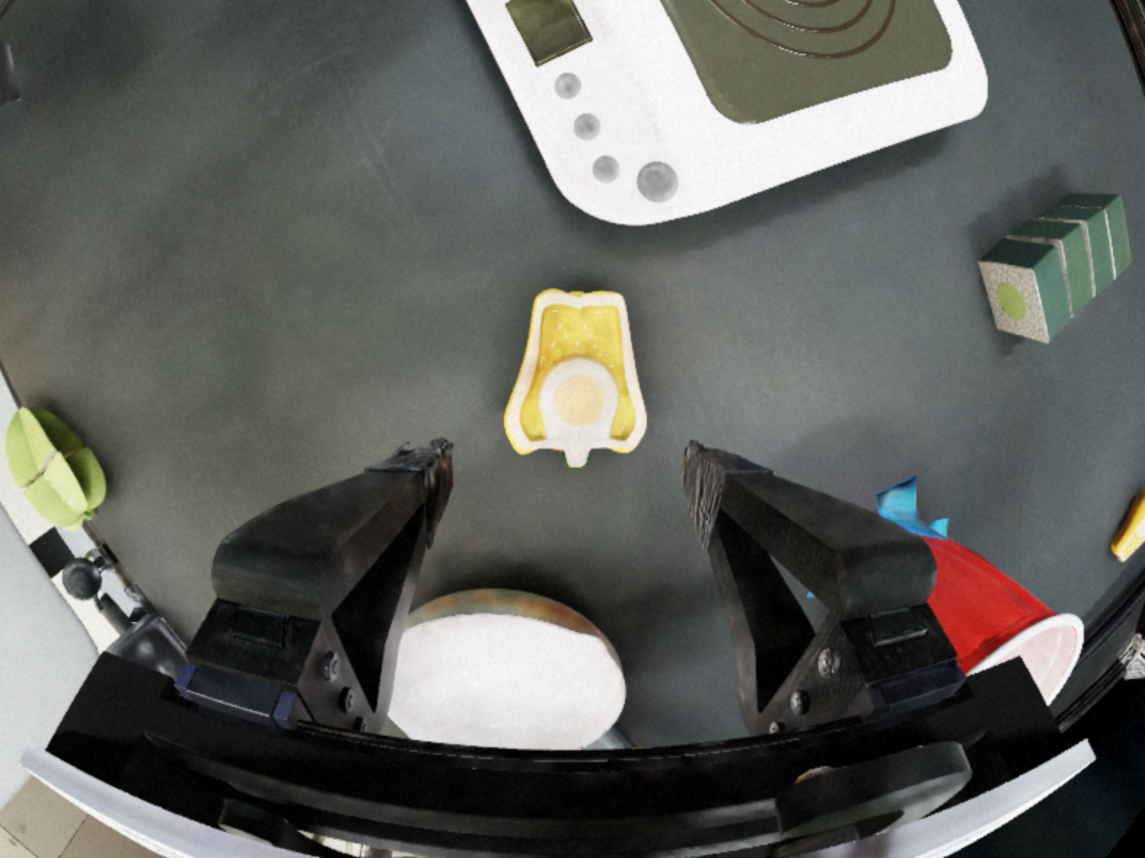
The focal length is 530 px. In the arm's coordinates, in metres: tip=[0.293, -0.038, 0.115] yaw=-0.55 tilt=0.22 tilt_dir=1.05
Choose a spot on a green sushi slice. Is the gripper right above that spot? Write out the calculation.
Green sushi slice: at (1067, 239)
Where the gripper would land: (565, 412)
Error right in the picture ≈ 0.217 m
Error up in the picture ≈ 0.081 m
Picture right, in the arm's axes = (cos(yaw), sin(yaw)) = (cos(-0.55), sin(-0.55)) = (0.853, -0.523)
Picture up, in the arm's axes = (-sin(yaw), cos(yaw)) = (0.523, 0.853)
Move = error right × picture right + error up × picture up = 0.217 × (0.853, -0.523) + 0.081 × (0.523, 0.853) = (0.227, -0.044) m
New position = tip + move = (0.293, -0.038) + (0.227, -0.044) = (0.520, -0.082) m
Length of the move = √(0.227² + (-0.044)²) = 0.231 m
Lined up (within 0.02 m)? 0.231 ≥ 0.02, so no
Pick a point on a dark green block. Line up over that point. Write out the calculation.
Dark green block: at (1026, 276)
Where the gripper would land: (565, 412)
Error right in the picture ≈ 0.193 m
Error up in the picture ≈ 0.062 m
Picture right, in the arm's axes = (cos(yaw), sin(yaw)) = (cos(-0.55), sin(-0.55)) = (0.853, -0.523)
Picture up, in the arm's axes = (-sin(yaw), cos(yaw)) = (0.523, 0.853)
Move = error right × picture right + error up × picture up = 0.193 × (0.853, -0.523) + 0.062 × (0.523, 0.853) = (0.197, -0.048) m
New position = tip + move = (0.293, -0.038) + (0.197, -0.048) = (0.490, -0.086) m
Length of the move = √(0.197² + (-0.048)²) = 0.203 m
Lined up before moving (within 0.02 m)? 0.203 ≥ 0.02, so no
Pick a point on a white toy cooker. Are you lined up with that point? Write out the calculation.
White toy cooker: at (670, 31)
Where the gripper would land: (565, 412)
Error right in the picture ≈ 0.029 m
Error up in the picture ≈ 0.125 m
Picture right, in the arm's axes = (cos(yaw), sin(yaw)) = (cos(-0.55), sin(-0.55)) = (0.853, -0.523)
Picture up, in the arm's axes = (-sin(yaw), cos(yaw)) = (0.523, 0.853)
Move = error right × picture right + error up × picture up = 0.029 × (0.853, -0.523) + 0.125 × (0.523, 0.853) = (0.090, 0.091) m
New position = tip + move = (0.293, -0.038) + (0.090, 0.091) = (0.383, 0.053) m
Length of the move = √(0.090² + 0.091²) = 0.128 m
Lined up (within 0.02 m)? 0.128 ≥ 0.02, so no
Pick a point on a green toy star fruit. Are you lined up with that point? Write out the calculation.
Green toy star fruit: at (79, 478)
Where the gripper would land: (565, 412)
Error right in the picture ≈ -0.248 m
Error up in the picture ≈ -0.056 m
Picture right, in the arm's axes = (cos(yaw), sin(yaw)) = (cos(-0.55), sin(-0.55)) = (0.853, -0.523)
Picture up, in the arm's axes = (-sin(yaw), cos(yaw)) = (0.523, 0.853)
Move = error right × picture right + error up × picture up = -0.248 × (0.853, -0.523) + (-0.056) × (0.523, 0.853) = (-0.241, 0.082) m
New position = tip + move = (0.293, -0.038) + (-0.241, 0.082) = (0.052, 0.044) m
Length of the move = √((-0.241)² + 0.082²) = 0.255 m
Lined up (within 0.02 m)? 0.255 ≥ 0.02, so no
